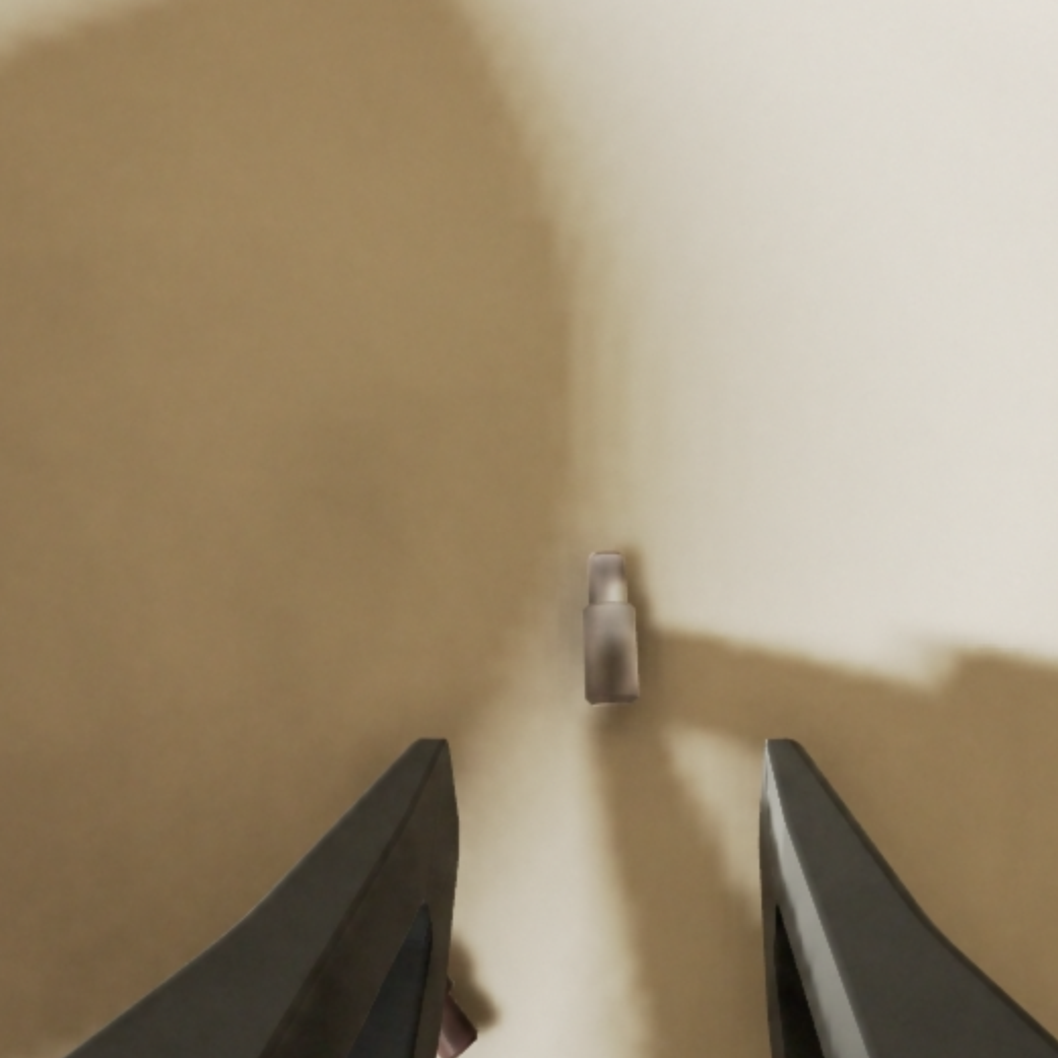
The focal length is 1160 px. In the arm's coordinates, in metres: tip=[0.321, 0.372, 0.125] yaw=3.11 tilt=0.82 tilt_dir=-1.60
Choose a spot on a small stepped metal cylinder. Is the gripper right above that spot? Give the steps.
Small stepped metal cylinder: pixel (600, 640)
Where the gripper would land: (621, 792)
Error right in the picture: about -0.003 m
Error up in the picture: about 0.019 m
Picture right, in the arm's axes = (cos(yaw), sin(yaw)) = (cos(3.11), sin(3.11)) = (-1.000, 0.032)
Picture up, in the arm's axes = (-sin(yaw), cos(yaw)) = (-0.032, -1.000)
Move = error right * picture right + error up * picture up = -0.003 * (-1.000, 0.032) + 0.019 * (-0.032, -1.000) = (0.002, -0.019) m
Target = tip + move = (0.321, 0.372) + (0.002, -0.019) = (0.323, 0.353) m
Distance to move = sqrt(0.002^2 + (-0.019)^2) = 0.019 m
Lined up (within 0.02 m)? 0.019 < 0.02, so yes
